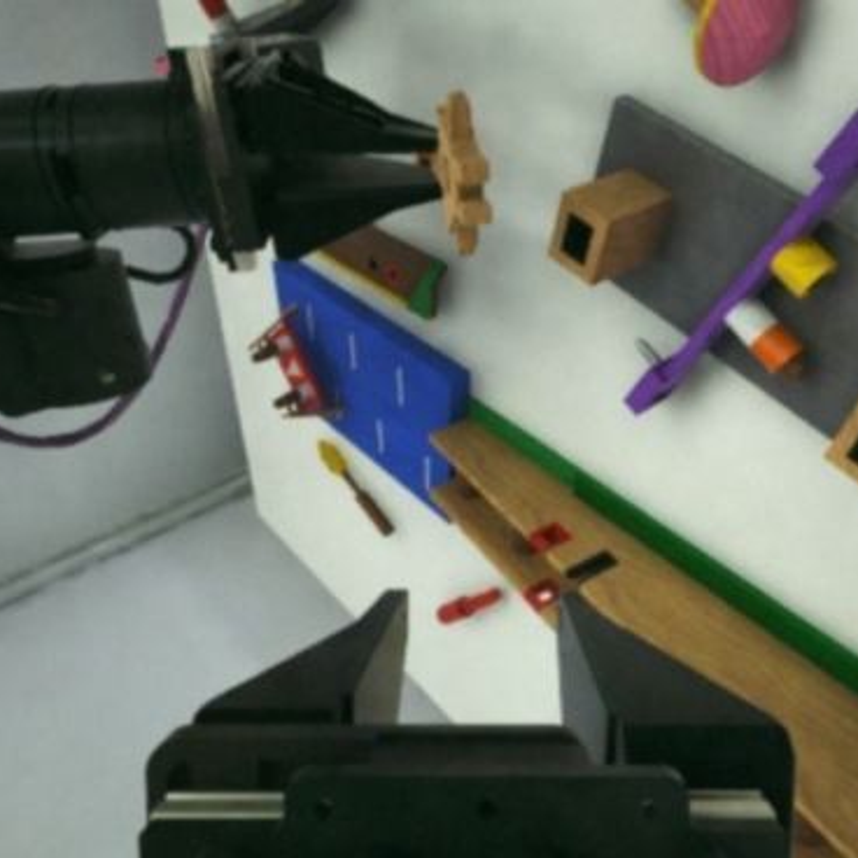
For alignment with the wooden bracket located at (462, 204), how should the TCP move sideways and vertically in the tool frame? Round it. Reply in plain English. For the TCP to aim directly at the wooden bracket located at (462, 204), the required in-plane correction is 0 inches left and 5 inches up.
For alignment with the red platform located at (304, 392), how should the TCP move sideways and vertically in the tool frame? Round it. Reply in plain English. For the TCP to aim directly at the red platform located at (304, 392), the required in-plane correction is 5 inches left and 3 inches up.
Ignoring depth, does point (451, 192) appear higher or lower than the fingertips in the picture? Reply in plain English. In the picture, point (451, 192) appears higher than the fingertips.
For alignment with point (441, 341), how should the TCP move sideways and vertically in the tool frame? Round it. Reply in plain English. For the TCP to aim directly at point (441, 341), the required in-plane correction is 1 inch left and 4 inches up.
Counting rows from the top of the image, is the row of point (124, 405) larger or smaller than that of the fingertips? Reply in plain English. The row number is smaller for point (124, 405).
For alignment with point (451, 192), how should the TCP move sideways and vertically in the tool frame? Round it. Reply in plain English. For the TCP to aim directly at point (451, 192), the required in-plane correction is 0 inches left and 5 inches up.
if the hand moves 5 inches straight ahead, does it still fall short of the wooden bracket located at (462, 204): No.
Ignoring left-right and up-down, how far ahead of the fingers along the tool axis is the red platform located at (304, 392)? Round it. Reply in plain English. Depth-wise, along the approach, the red platform located at (304, 392) lies in front of the fingers by 16 inches.
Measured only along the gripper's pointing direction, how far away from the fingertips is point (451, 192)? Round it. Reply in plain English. In the gripper's forward direction, the gap from the tips to point (451, 192) measures 4 inches.
